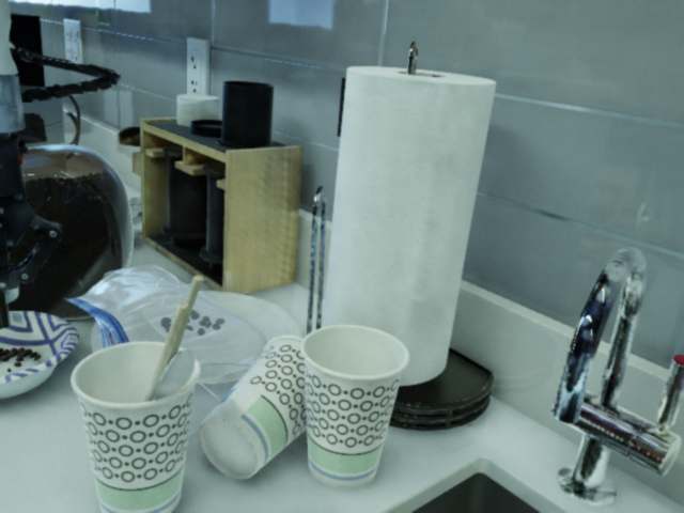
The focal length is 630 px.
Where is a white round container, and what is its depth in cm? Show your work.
Location: (188, 103)
Endpoints: (177, 110), (219, 110)
Span in pixels = 219 - 177 = 42 px
Real span ≈ 6.2 cm
Distance = focal length · real span / span in pixels = 630 · 6.2 / 42 = 93.0 cm
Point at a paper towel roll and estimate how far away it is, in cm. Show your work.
Location: (418, 187)
Endpoints: (332, 218), (469, 234)
Span in pixels = √((469 - 332)² + (234 - 218)²) = 138 px
Real span ≈ 12.8 cm
Distance = focal length · real span / span in pixels = 630 · 12.8 / 138 = 58.4 cm
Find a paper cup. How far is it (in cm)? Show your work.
Location: (343, 406)
Endpoints: (354, 324), (354, 487)
Span in pixels = 487 - 324 = 163 px
Real span ≈ 13.5 cm
Distance = focal length · real span / span in pixels = 630 · 13.5 / 163 = 52.2 cm
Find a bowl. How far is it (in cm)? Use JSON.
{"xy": [48, 344], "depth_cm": 67.7}
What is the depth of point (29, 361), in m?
0.664
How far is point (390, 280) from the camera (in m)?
0.568
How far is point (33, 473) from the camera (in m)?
0.511
